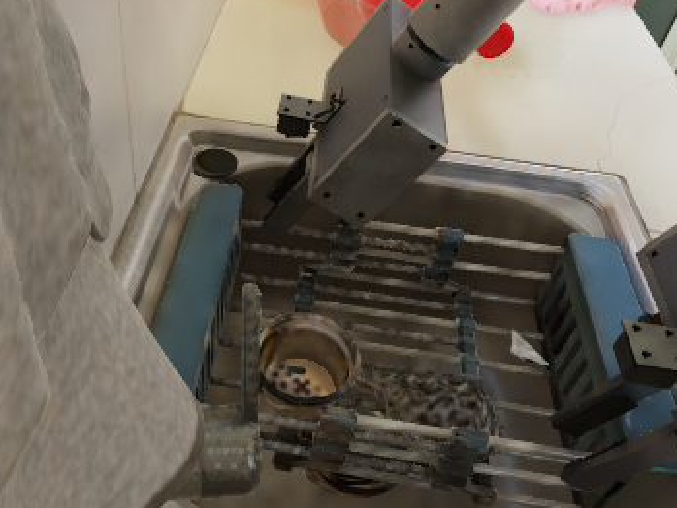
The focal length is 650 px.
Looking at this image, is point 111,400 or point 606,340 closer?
point 111,400

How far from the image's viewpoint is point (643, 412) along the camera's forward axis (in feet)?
1.45

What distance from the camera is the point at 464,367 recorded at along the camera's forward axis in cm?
54.0

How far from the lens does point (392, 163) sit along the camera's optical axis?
397mm

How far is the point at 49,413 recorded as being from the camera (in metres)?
0.10

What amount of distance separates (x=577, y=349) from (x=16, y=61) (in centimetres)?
49.6

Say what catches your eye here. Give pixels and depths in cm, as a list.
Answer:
- tap lever (233, 423): 30.7 cm
- drain rack (584, 272): 52.0 cm

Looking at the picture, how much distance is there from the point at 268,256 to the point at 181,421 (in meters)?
0.50

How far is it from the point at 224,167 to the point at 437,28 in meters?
0.23

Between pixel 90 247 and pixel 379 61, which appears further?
pixel 379 61

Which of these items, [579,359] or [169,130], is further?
[169,130]

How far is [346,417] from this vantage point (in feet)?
1.36

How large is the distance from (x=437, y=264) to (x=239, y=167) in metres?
0.19

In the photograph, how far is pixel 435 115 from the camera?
405mm

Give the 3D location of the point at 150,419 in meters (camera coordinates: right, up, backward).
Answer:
(-0.039, -0.034, -0.135)

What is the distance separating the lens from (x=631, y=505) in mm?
469

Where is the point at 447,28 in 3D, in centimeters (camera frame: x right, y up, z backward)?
(6.4, 13.7, -39.7)

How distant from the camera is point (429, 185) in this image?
0.58 meters
